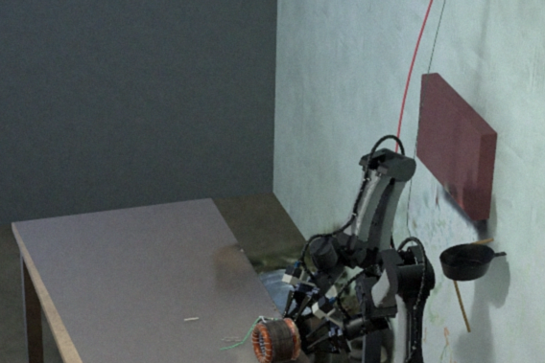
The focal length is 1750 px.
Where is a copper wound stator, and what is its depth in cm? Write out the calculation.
Pixel: (276, 345)
Opposite edges: (271, 318), (280, 362)
Apparent size = √((280 - 271)² + (362 - 318)²) = 45 px
Physical size ≈ 11.6 cm
Depth = focal length × physical size / apparent size = 1750 × 11.6 / 45 = 451.1 cm
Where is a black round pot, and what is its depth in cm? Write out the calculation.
Pixel: (472, 261)
Opposite edges: (441, 266), (494, 257)
Apparent size = √((494 - 441)² + (266 - 257)²) = 54 px
Physical size ≈ 14.9 cm
Depth = focal length × physical size / apparent size = 1750 × 14.9 / 54 = 482.9 cm
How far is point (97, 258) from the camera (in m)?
4.852
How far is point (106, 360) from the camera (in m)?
4.398
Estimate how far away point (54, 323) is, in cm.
455.1
